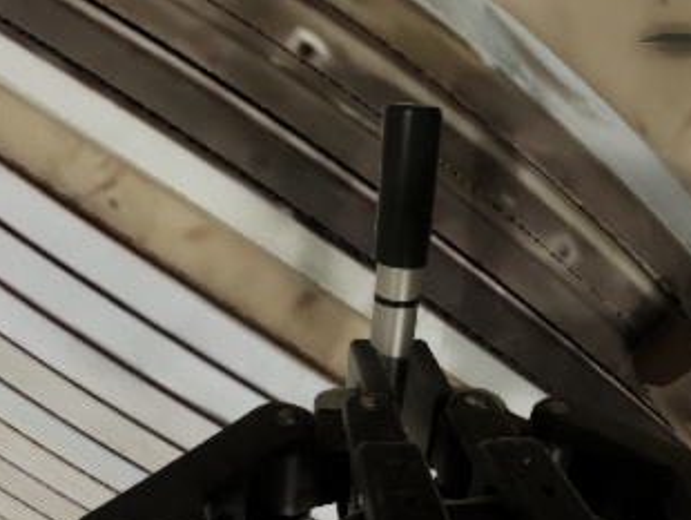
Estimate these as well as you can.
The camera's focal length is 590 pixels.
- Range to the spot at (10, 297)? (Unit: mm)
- Around 224 millimetres.
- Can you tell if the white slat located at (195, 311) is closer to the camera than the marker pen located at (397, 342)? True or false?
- False.
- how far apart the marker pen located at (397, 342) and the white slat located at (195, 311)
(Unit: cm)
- Around 10.8 centimetres.
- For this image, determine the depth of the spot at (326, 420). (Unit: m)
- Around 0.126 metres.
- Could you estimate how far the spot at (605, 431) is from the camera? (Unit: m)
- Around 0.114 metres.
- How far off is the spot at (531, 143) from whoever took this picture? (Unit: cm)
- Around 22.6 centimetres.
